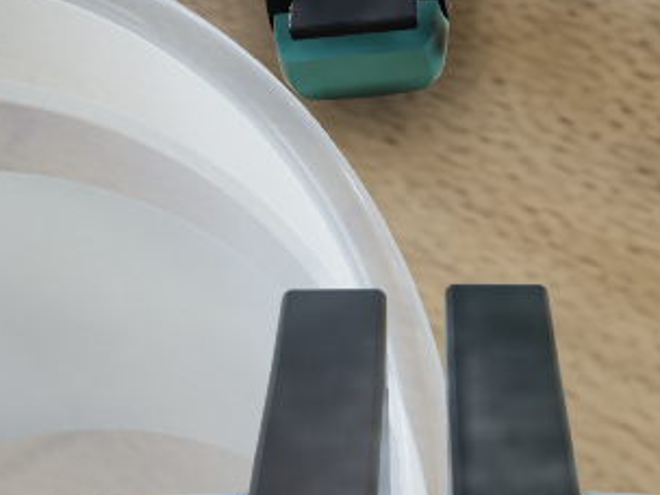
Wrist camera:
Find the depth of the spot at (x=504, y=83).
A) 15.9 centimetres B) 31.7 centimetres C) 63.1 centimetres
B)
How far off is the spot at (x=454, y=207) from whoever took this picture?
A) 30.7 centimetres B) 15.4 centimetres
A)
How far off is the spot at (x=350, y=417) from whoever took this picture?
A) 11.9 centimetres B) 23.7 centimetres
A)
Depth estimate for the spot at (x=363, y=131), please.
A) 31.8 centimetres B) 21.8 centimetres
A)
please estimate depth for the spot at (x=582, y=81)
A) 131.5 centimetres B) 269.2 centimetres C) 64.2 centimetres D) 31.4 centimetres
D)
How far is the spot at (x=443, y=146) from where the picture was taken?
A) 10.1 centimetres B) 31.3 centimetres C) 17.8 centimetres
B)
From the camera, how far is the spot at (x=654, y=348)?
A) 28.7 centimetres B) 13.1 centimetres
A)
